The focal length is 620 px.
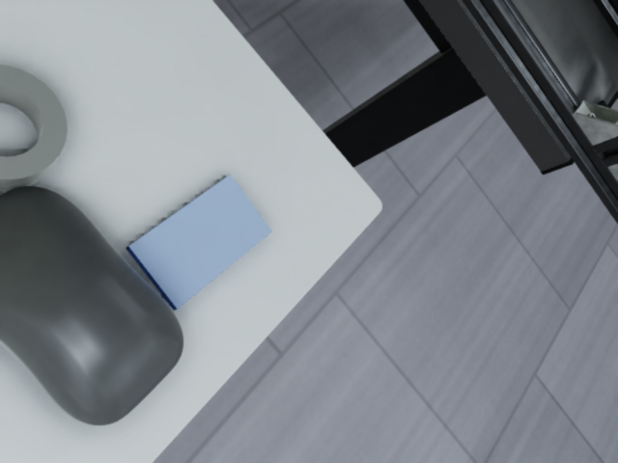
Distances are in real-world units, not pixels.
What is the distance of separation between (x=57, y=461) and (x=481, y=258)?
1.286 metres

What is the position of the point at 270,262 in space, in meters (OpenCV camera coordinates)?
(-0.021, 0.017, 0.333)

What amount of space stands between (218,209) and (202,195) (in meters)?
0.011

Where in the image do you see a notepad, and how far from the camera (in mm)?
[226,230], 318 mm

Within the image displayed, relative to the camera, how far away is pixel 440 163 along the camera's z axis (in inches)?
56.74

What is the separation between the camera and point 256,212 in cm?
32.9

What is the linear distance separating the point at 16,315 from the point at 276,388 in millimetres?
898

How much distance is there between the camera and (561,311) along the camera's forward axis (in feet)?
5.064

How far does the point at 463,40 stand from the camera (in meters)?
0.459

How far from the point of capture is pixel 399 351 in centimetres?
125.7

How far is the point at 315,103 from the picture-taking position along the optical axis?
1.290m

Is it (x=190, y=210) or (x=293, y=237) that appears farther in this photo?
(x=293, y=237)

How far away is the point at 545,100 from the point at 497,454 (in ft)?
3.524

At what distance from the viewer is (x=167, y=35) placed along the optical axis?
1.089ft

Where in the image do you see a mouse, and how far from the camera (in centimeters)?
(52,290), 24.2 centimeters

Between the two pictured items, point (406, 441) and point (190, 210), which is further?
point (406, 441)

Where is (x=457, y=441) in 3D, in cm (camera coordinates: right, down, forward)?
(30.8, 43.6, 128.2)

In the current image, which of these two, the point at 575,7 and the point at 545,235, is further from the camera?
the point at 545,235

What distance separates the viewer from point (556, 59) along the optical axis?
19.19 inches
